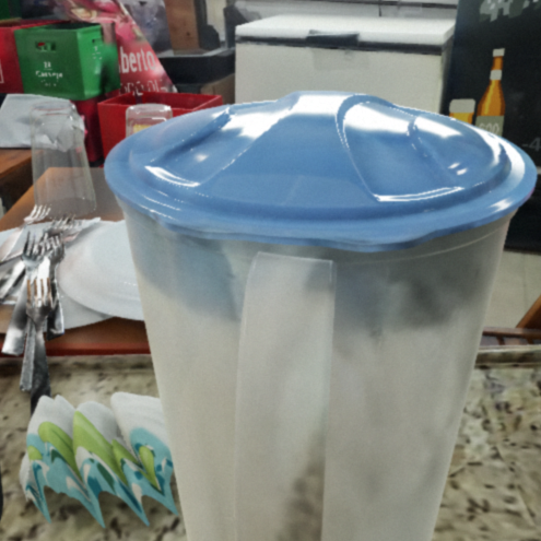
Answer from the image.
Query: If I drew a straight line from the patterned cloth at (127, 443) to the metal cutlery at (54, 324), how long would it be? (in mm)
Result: 191 mm
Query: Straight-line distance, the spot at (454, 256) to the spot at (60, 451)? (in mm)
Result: 298 mm
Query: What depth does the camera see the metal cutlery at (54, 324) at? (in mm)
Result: 566 mm
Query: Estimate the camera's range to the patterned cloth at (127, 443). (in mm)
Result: 418 mm
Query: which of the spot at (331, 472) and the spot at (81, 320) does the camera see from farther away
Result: the spot at (81, 320)
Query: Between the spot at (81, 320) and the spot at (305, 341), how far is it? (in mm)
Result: 465 mm
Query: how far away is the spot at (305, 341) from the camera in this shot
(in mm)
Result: 167 mm
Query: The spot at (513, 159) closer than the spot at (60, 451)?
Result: yes
